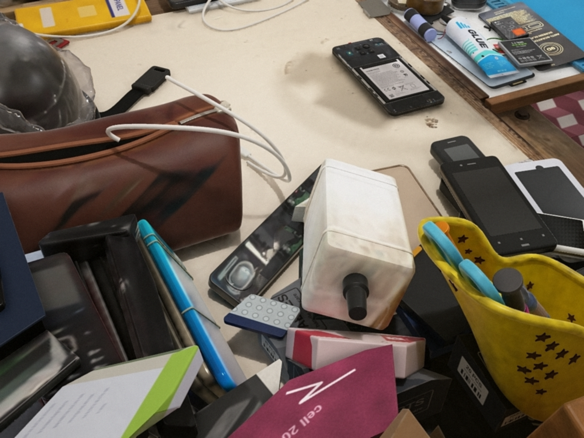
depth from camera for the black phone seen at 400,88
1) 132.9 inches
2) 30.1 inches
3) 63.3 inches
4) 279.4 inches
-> 2
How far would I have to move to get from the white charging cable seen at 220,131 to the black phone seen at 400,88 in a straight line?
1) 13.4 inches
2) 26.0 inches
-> 1
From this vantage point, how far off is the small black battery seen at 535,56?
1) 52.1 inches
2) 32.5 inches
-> 2
